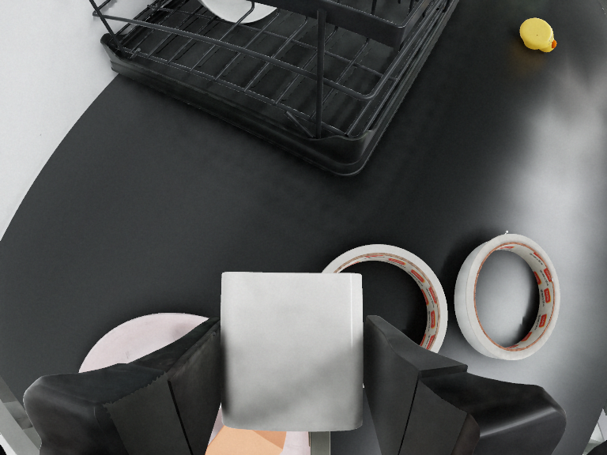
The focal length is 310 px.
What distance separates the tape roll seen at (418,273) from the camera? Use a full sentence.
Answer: The camera is separated from the tape roll seen at (418,273) by 7.6 inches.
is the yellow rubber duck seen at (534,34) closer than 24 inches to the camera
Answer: yes
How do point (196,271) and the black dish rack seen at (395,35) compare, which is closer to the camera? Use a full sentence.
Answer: Of the two, point (196,271) and the black dish rack seen at (395,35), the one nearest the camera is the black dish rack seen at (395,35).
